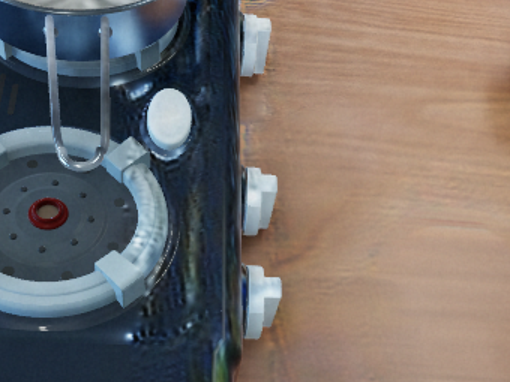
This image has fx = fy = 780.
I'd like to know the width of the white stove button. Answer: 0.7 inches
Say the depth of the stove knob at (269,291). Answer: 11.2 inches
